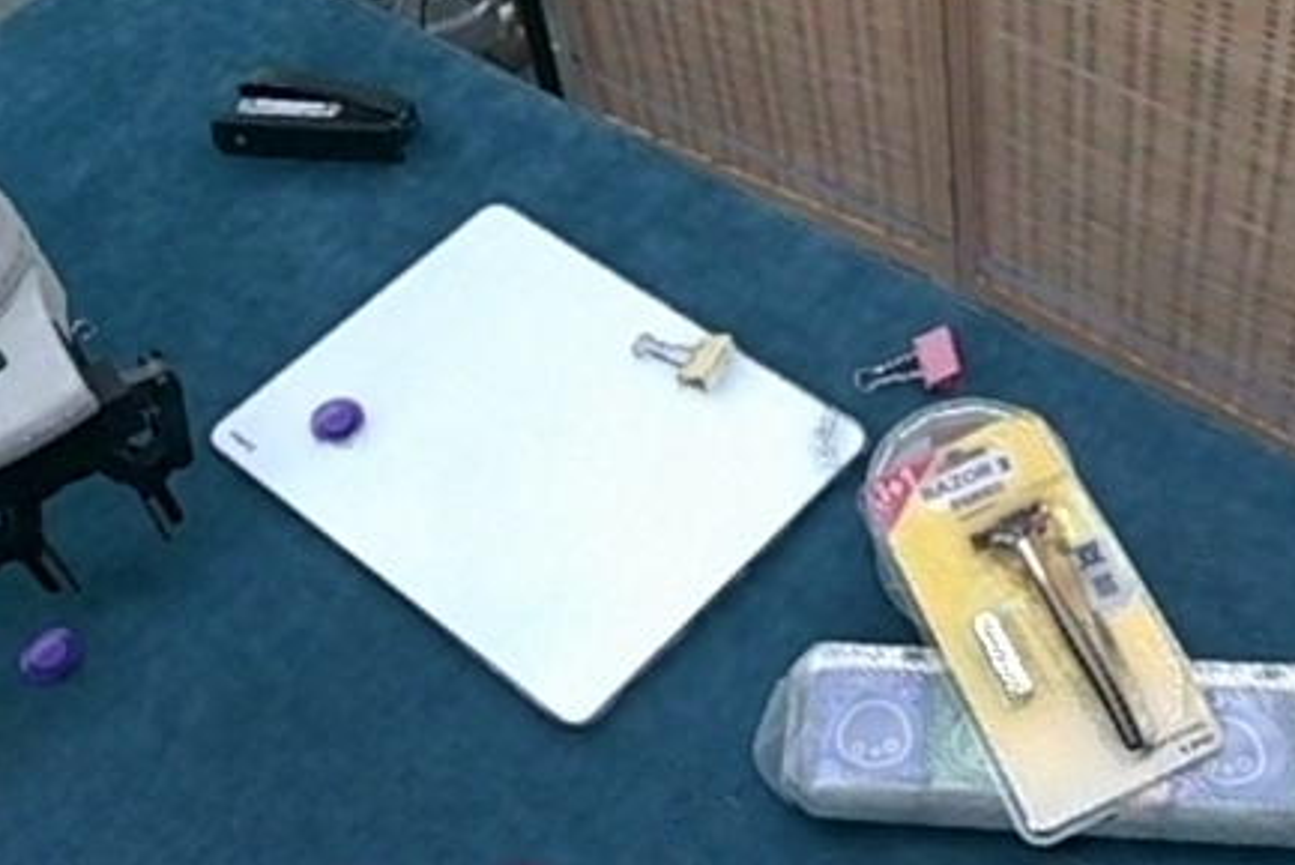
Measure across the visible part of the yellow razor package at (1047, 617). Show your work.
Real span ~ 10.1 cm
Edge pixels: (939, 672), (1135, 574)
Span in the image = sqrt((1135 - 939)**2 + (672 - 574)**2) = 219 px
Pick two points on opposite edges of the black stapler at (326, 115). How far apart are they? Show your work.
Real span ~ 11.5 cm
Edge pixels: (236, 111), (421, 121)
Span in the image = sqrt((421 - 236)**2 + (121 - 111)**2) = 185 px
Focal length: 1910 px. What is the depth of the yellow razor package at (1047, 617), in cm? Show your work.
Depth = focal length * real span / span in the image = 1910 * 10.1 / 219 = 88.1 cm
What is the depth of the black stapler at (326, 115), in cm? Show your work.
Depth = focal length * real span / span in the image = 1910 * 11.5 / 185 = 118.7 cm
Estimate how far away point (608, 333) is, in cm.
106.3
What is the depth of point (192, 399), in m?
1.067
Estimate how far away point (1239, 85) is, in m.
1.534
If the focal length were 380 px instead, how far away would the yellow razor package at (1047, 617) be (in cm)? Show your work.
Depth = focal length * real span / span in the image = 380 * 10.1 / 219 = 17.5 cm
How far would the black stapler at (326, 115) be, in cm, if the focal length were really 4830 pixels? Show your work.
Depth = focal length * real span / span in the image = 4830 * 11.5 / 185 = 300.2 cm
